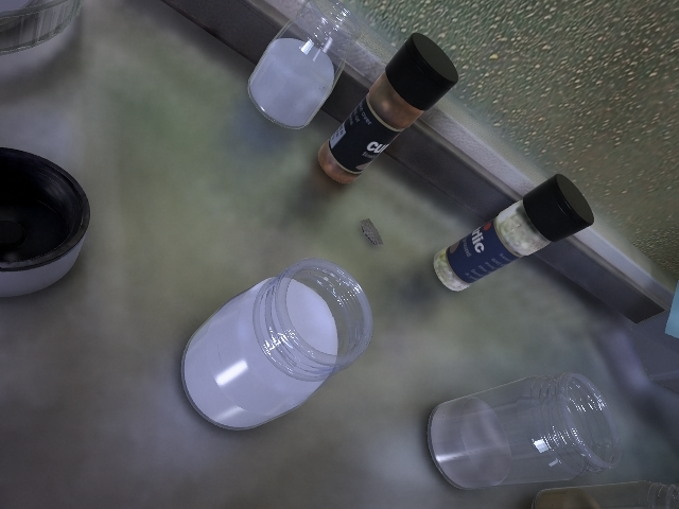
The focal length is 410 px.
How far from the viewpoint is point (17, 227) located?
16.8cm

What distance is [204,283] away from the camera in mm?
214

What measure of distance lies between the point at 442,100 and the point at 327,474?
1.070 ft

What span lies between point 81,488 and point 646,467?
1.563 ft

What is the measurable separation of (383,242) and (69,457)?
23.3 cm

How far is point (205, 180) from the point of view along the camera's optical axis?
24.6cm

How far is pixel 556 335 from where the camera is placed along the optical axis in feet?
1.35

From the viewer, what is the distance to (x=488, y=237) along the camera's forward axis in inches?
11.89

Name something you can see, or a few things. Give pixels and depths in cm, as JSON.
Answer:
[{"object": "tall brown spice jar", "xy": [375, 132], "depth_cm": 28.1}, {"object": "clear glass jar", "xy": [470, 431], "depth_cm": 22.4}]

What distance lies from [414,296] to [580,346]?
24.4cm

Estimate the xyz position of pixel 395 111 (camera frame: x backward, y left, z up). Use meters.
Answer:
(-0.266, -0.037, 0.094)

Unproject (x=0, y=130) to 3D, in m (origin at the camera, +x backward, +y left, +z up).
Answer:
(-0.190, 0.159, 0.058)

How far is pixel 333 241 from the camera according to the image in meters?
0.29

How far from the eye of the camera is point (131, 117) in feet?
0.78

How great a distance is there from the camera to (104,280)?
186 millimetres

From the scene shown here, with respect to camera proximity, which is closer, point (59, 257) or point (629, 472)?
point (59, 257)

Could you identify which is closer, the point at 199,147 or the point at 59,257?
the point at 59,257

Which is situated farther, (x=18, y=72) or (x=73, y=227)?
(x=18, y=72)
